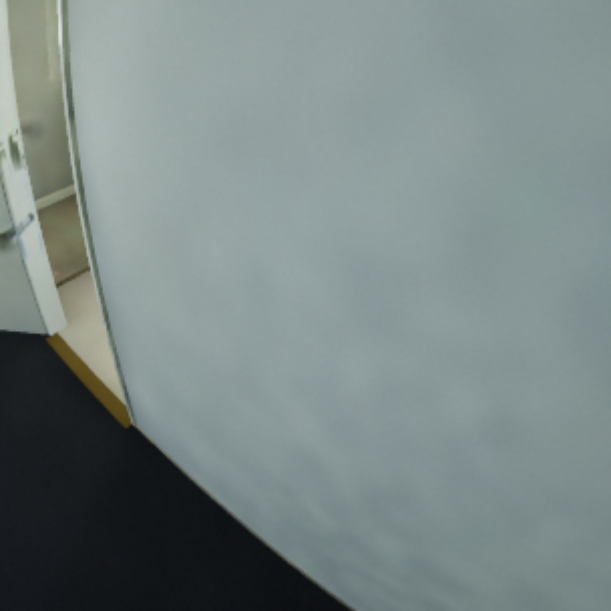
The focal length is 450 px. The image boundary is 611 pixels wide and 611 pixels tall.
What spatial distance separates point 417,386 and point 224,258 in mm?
435

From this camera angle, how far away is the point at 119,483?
1.65 m

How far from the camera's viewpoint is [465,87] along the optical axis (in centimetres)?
43.7

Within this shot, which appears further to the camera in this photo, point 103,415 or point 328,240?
point 103,415

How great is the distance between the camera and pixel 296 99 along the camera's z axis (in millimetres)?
585

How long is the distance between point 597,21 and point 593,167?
154 millimetres

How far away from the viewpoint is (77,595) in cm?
125.6

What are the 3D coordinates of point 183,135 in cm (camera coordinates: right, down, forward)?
(-22.1, -31.4, 76.8)

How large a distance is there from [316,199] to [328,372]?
32.8 centimetres

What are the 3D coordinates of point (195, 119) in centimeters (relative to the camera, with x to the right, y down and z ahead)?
(-19.0, -32.7, 72.9)

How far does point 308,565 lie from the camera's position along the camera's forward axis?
1411 millimetres

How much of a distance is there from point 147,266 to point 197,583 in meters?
1.15

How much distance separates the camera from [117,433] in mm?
1827

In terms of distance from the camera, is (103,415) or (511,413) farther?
(103,415)

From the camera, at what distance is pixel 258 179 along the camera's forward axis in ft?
2.31

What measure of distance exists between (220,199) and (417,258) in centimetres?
38.4

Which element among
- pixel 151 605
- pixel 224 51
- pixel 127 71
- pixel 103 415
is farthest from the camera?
pixel 103 415

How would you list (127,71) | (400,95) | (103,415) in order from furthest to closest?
(103,415) > (127,71) > (400,95)

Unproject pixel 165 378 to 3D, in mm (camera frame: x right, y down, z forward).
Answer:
(-441, 228, 1361)

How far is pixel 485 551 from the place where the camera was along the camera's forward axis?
2.516 ft

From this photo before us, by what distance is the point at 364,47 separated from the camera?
0.48m

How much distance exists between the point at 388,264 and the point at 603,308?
29.6cm

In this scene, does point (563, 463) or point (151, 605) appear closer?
point (563, 463)
